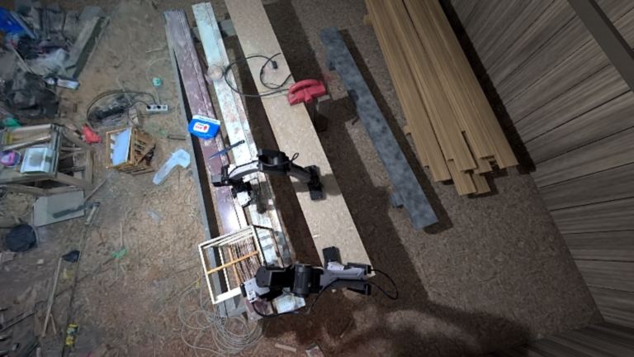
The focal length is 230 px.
- Tell me the distance from the viewpoint to the wooden slatted crate at pixel column 136, row 134. (in meters) Round it. Answer in a sentence.
- In this image, the depth of the wooden slatted crate at pixel column 136, row 134 is roughly 1.8m.
- Tell me the distance from the viewpoint to the blue glue bag at pixel column 209, row 125. (in meters) Round it. Answer in a sentence.
- The picture puts the blue glue bag at pixel column 209, row 125 at a depth of 1.4m.
- For this image, determine the depth of the crate top board at pixel column 116, row 159. (in meters) Round it. Answer in a sentence.
- The distance from the camera to the crate top board at pixel column 116, row 159 is 1.7m.
- Give me the depth of the surface at column 305, row 353. (in meters) Round it. Use a full sentence.
- The distance from the camera to the surface at column 305, row 353 comes out to 1.6m.
